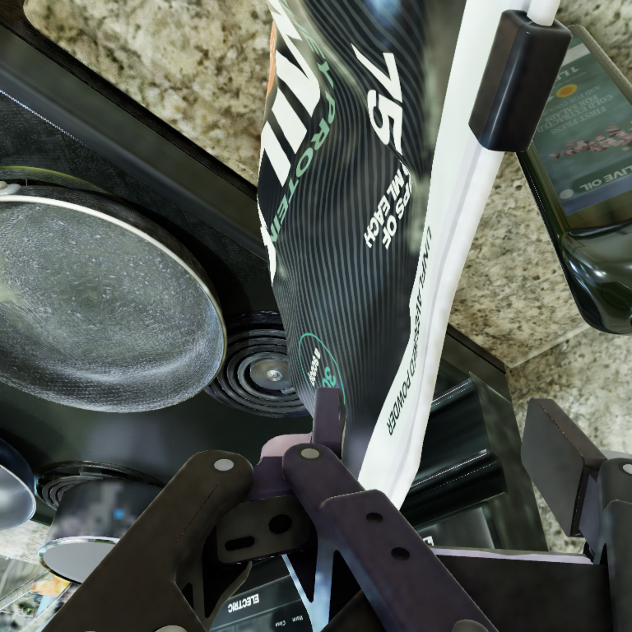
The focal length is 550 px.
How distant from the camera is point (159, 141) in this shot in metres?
0.449

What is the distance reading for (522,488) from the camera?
546 mm

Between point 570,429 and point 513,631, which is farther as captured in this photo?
point 570,429

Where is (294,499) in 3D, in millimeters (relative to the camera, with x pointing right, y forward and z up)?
(-5, 115, -39)

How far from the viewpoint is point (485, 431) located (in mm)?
557

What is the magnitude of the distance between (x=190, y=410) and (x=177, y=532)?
606 millimetres

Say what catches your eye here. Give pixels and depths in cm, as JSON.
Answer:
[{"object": "frying pan", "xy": [72, 324], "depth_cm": 55.1}]

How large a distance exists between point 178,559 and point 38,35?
456mm

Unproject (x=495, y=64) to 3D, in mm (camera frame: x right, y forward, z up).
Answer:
(32, 98, 45)

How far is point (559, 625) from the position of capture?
3.13 inches

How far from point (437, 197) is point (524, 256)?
1.452ft

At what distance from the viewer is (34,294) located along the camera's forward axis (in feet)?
1.713

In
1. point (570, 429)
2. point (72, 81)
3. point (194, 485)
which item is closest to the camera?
point (194, 485)

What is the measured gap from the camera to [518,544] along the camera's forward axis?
48.9 centimetres

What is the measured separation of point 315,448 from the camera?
0.122m

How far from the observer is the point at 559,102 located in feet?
1.113

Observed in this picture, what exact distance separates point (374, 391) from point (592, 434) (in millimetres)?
410

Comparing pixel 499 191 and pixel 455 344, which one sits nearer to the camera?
pixel 499 191
